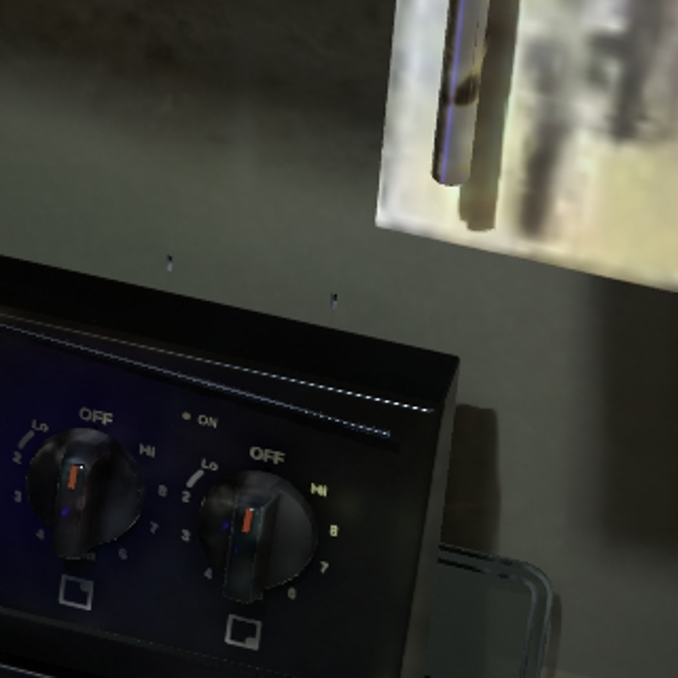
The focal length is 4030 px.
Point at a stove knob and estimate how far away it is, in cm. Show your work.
Location: (104, 505)
Endpoints: (60, 432), (109, 540)
Span in pixels = sqrt((109 - 60)**2 + (540 - 432)**2) = 119 px
True span ~ 5.0 cm
Distance from the camera = focal length * true span / span in pixels = 4030 * 5.0 / 119 = 169.3 cm
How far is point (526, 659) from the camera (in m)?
1.80
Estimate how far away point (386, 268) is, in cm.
170.4
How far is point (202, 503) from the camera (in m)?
1.65
